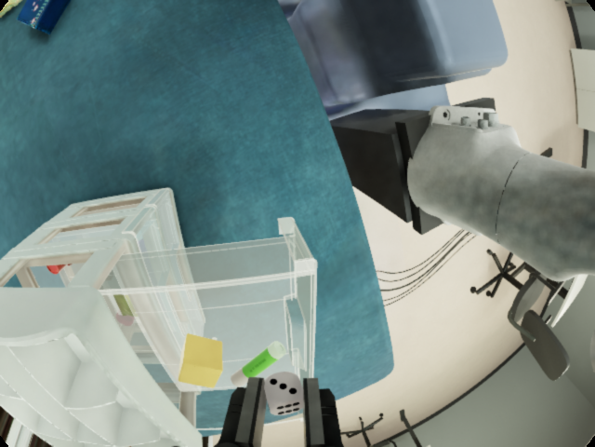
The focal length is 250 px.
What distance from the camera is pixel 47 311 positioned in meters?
0.075

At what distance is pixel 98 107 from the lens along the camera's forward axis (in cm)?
20.5

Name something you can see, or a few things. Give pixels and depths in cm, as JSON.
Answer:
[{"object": "yellow cube", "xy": [205, 355], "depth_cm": 17.9}, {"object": "green tube", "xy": [258, 363], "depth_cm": 20.6}, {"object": "die", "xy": [288, 397], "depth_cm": 9.6}]

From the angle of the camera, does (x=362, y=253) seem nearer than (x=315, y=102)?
No

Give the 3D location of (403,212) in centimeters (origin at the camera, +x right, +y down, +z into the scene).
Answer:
(16.3, -1.6, 36.2)

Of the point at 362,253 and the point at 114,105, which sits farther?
the point at 362,253

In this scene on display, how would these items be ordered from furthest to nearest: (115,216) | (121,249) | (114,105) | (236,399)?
(114,105) → (115,216) → (121,249) → (236,399)

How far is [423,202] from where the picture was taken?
30.9 centimetres

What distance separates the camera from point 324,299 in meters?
0.385

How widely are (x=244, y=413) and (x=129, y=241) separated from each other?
0.443 ft

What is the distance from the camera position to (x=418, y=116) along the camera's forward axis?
11.22 inches

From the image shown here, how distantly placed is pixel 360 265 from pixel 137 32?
1.427 ft

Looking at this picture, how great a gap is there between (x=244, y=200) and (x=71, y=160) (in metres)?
0.238

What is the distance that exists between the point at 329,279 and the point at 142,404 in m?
0.302

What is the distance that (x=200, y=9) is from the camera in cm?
19.1

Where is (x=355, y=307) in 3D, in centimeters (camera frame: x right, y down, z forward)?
(10.0, 14.5, 40.9)

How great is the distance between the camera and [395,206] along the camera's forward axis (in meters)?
0.382

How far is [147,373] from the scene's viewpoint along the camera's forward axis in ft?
0.418
